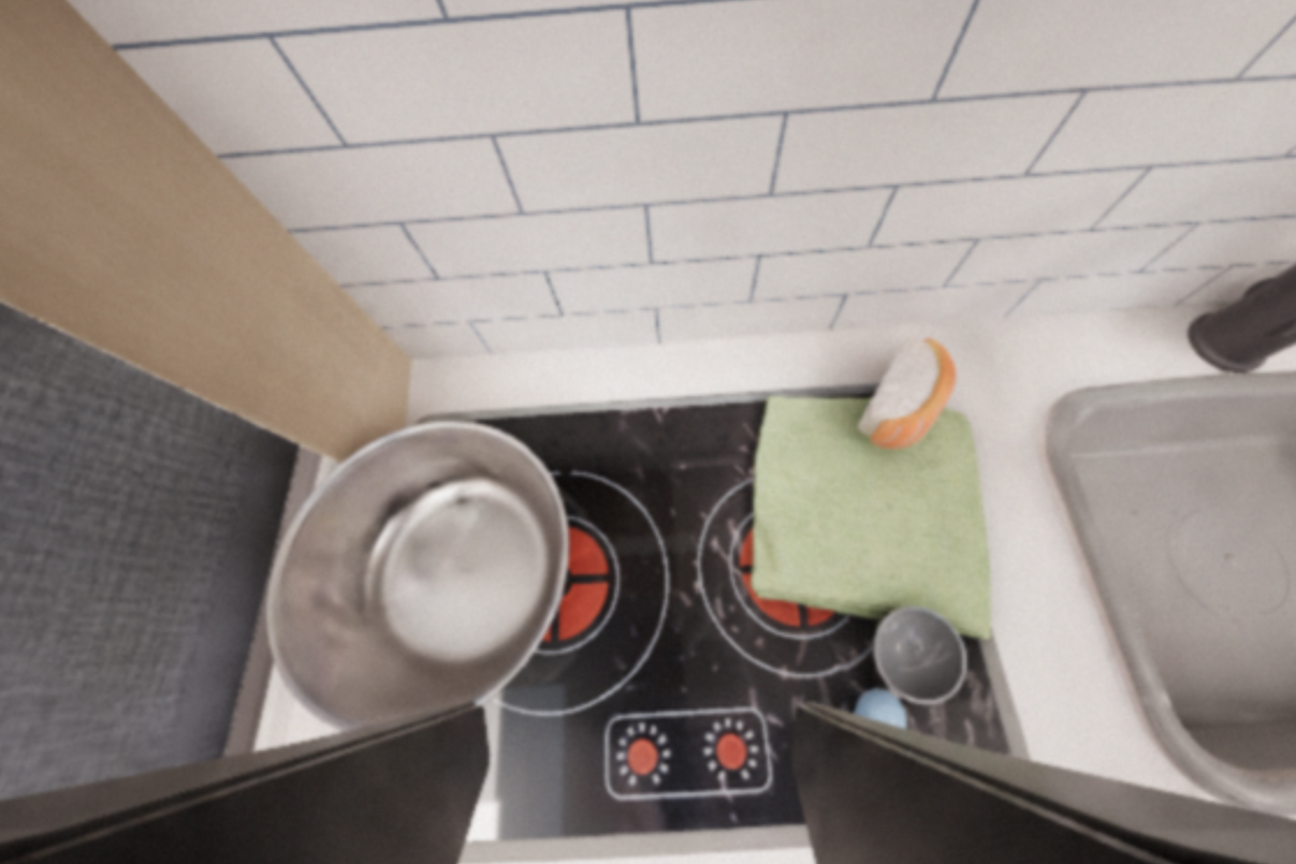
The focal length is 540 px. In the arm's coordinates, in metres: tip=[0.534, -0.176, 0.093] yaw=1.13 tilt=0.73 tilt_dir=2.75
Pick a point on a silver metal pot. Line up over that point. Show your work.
Silver metal pot: pixel (416, 517)
Spot straight below the gripper: (672, 667)
Offset right in the image ≈ -0.128 m
Offset up in the image ≈ 0.066 m
Image right, in the arm's axes = (cos(yaw), sin(yaw)) = (cos(1.13), sin(1.13)) = (0.427, 0.904)
Image up, in the arm's axes = (-sin(yaw), cos(yaw)) = (-0.904, 0.427)
Move = offset right × image right + offset up × image up = -0.128 × (0.427, 0.904) + 0.066 × (-0.904, 0.427) = (-0.114, -0.088) m
Target = tip + move = (0.534, -0.176) + (-0.114, -0.088) = (0.420, -0.264) m
Length of the move = √((-0.114)² + (-0.088)²) = 0.144 m
Lined up already (within 0.02 m)? 0.144 ≥ 0.02, so no
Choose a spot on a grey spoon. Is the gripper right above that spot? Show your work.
Grey spoon: pixel (928, 645)
Spot straight below the gripper: (672, 667)
Offset right in the image ≈ 0.111 m
Offset up in the image ≈ 0.009 m
Image right, in the arm's axes = (cos(yaw), sin(yaw)) = (cos(1.13), sin(1.13)) = (0.427, 0.904)
Image up, in the arm's axes = (-sin(yaw), cos(yaw)) = (-0.904, 0.427)
Move = offset right × image right + offset up × image up = 0.111 × (0.427, 0.904) + 0.009 × (-0.904, 0.427) = (0.039, 0.104) m
Target = tip + move = (0.534, -0.176) + (0.039, 0.104) = (0.573, -0.072) m
Length of the move = √(0.039² + 0.104²) = 0.111 m
Lined up (within 0.02 m)? 0.111 ≥ 0.02, so no
